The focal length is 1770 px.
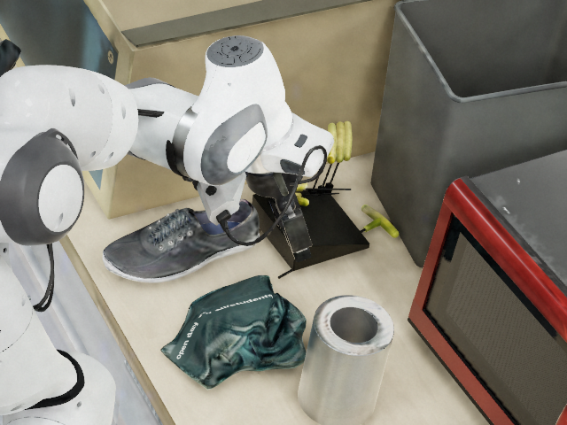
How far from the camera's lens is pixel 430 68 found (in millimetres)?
2456

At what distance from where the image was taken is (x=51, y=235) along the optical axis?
1.75 meters

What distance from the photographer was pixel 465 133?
2448mm

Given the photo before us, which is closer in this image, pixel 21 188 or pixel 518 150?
pixel 21 188

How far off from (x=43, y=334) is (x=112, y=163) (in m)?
0.21

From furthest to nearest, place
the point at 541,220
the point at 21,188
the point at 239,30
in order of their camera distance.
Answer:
the point at 239,30, the point at 541,220, the point at 21,188

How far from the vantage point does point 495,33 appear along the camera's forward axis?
264.1cm

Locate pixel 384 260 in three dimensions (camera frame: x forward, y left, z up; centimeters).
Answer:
(260.2, -14.8, -7.1)

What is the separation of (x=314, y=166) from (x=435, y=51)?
1.663ft

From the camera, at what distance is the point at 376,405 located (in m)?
2.40

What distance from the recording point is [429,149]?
2.50 m

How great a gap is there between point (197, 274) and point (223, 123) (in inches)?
19.23

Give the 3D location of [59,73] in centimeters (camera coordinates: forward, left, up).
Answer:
(184.8, 23.3, 14.5)

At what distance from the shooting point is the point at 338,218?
2.62m

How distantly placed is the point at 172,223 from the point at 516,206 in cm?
50.1

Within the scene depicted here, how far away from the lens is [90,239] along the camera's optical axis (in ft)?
8.38

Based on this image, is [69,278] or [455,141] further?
[69,278]

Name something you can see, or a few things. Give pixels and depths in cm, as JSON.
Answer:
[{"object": "hex key", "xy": [341, 140], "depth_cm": 260.5}, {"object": "silver metal cylinder", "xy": [354, 371], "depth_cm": 228.0}, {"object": "teal cloth", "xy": [218, 339], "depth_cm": 239.3}, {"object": "dark gray sneaker", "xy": [174, 251], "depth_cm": 249.2}]
